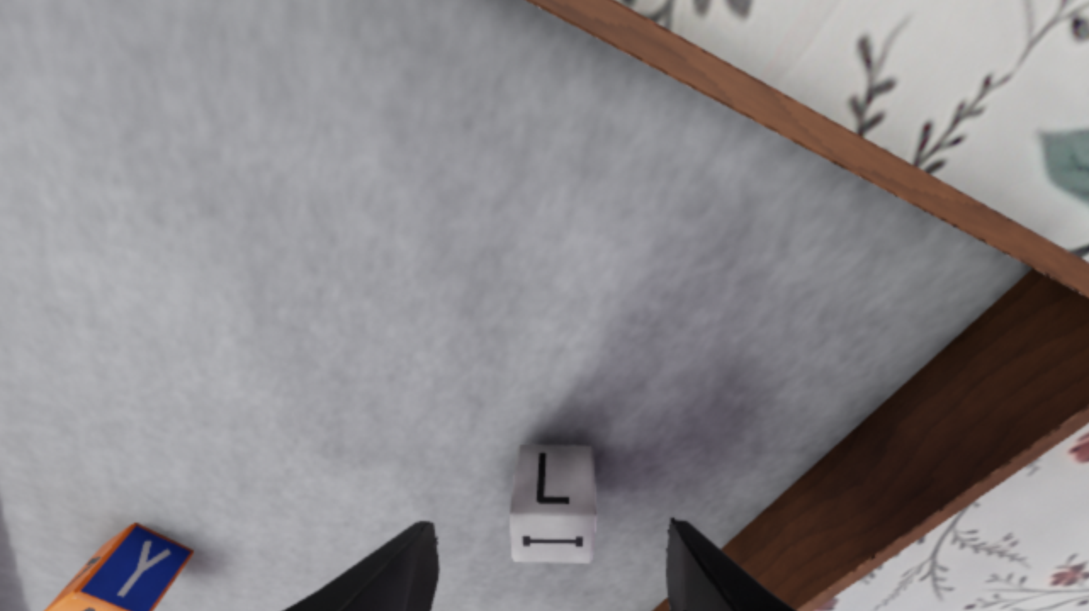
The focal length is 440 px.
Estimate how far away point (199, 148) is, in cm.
8.0
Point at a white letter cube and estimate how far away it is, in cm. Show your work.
Pixel: (549, 532)
Edge pixels: (511, 504), (595, 504)
Apparent size = 595 - 511 = 84 px
Actual size ≈ 1.9 cm
Distance from the camera = focal length * actual size / apparent size = 440 * 1.9 / 84 = 10.0 cm
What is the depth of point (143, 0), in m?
0.069
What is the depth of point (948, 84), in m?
0.080
